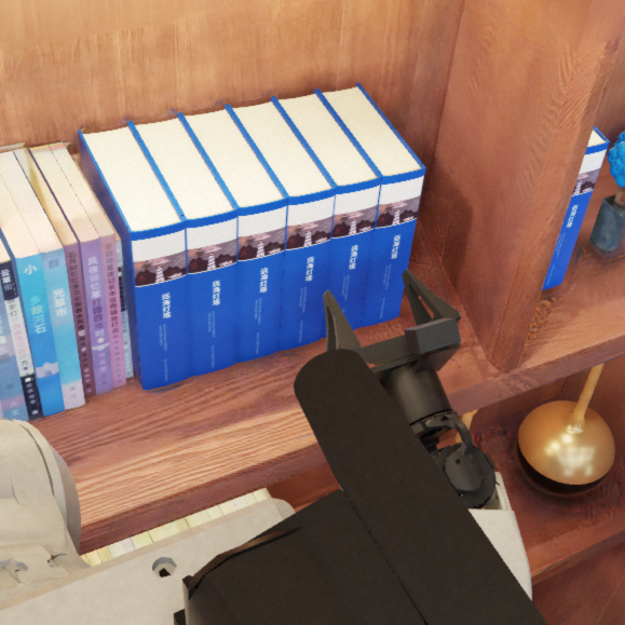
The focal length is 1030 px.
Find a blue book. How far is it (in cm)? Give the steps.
Position in the image: (338, 145)
Edges: (314, 89), (366, 282)
Size in pixels = sqrt((366 - 314)^2 + (282 - 89)^2) = 200 px
Real size: about 20.8 cm
Depth = focal length * real size / size in pixels = 1030 * 20.8 / 200 = 107.1 cm
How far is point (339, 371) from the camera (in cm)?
40.6
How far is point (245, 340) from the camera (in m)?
1.075
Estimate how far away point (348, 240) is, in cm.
104.4
